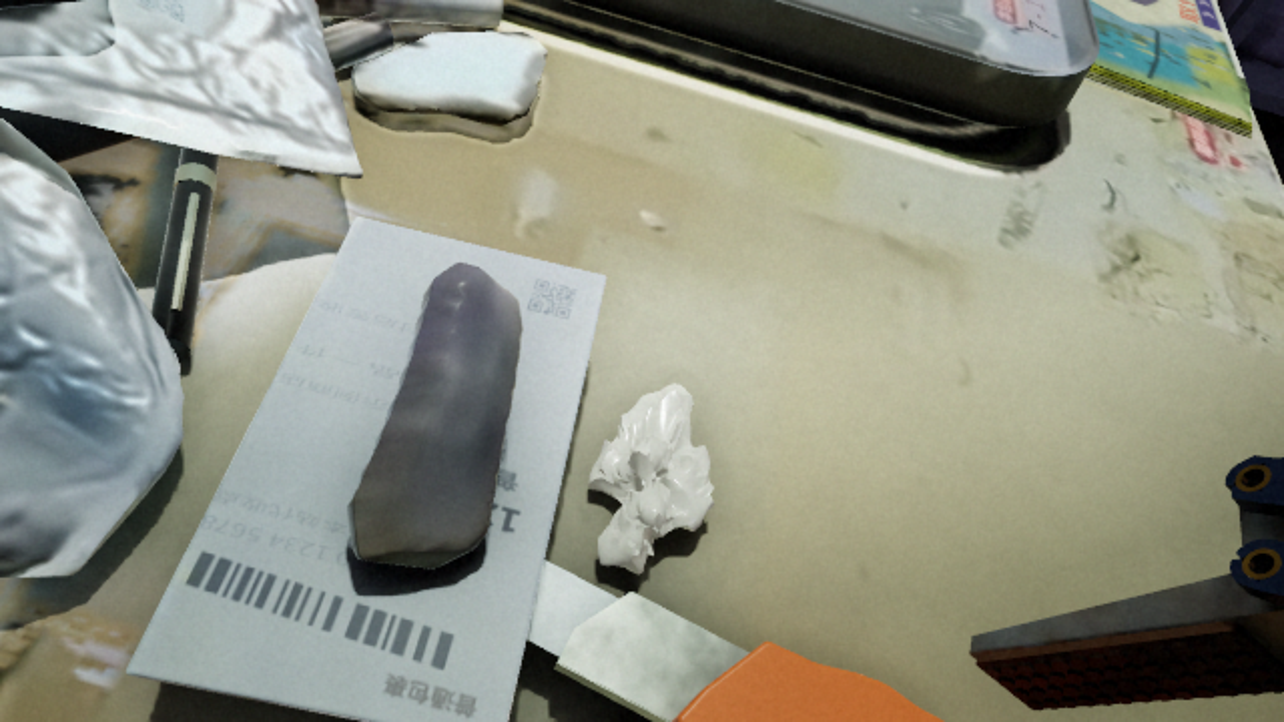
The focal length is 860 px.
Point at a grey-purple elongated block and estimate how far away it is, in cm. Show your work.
Location: (464, 339)
Endpoints: (400, 565), (501, 285)
Size in the image = sqrt((501 - 400)^2 + (565 - 285)^2) = 298 px
Actual size: about 6.3 cm
Depth = focal length * actual size / size in the image = 860 * 6.3 / 298 = 18.2 cm
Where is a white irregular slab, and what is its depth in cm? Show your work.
Location: (496, 89)
Endpoints: (351, 79), (539, 79)
Size in the image = 539 - 351 = 188 px
Actual size: about 6.4 cm
Depth = focal length * actual size / size in the image = 860 * 6.4 / 188 = 29.3 cm
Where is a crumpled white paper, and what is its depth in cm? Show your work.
Location: (653, 492)
Endpoints: (590, 488), (707, 471)
Size in the image = sqrt((707 - 590)^2 + (488 - 471)^2) = 118 px
Actual size: about 3.1 cm
Depth = focal length * actual size / size in the image = 860 * 3.1 / 118 = 22.6 cm
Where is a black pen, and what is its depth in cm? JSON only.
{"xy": [189, 201], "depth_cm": 23.9}
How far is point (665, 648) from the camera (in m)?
0.189
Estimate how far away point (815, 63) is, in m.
0.338
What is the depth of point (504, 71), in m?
0.303
